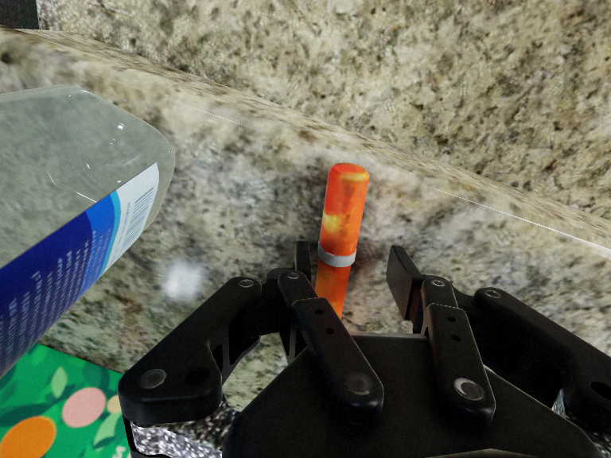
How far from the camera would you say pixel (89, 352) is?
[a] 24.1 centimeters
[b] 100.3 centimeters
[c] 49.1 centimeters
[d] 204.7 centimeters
[a]
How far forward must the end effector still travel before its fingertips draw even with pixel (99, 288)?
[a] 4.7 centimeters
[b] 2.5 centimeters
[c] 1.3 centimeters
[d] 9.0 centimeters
[b]
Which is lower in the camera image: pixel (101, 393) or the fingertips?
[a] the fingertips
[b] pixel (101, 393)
[b]
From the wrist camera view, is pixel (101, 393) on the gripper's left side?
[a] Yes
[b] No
[a]
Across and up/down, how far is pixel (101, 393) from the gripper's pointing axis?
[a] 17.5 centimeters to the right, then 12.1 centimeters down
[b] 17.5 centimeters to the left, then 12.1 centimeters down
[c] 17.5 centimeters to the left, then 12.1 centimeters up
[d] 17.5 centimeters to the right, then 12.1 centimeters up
[b]
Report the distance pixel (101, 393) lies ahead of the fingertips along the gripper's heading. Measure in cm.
2.1 centimeters
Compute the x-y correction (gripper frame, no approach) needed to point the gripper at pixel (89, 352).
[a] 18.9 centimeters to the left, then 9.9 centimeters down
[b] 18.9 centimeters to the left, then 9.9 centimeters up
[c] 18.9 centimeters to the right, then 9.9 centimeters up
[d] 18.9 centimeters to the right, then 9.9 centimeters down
[a]
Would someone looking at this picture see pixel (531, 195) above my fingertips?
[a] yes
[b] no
[a]
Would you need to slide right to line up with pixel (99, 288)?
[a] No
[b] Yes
[a]
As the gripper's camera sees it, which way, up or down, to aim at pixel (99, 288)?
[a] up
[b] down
[b]
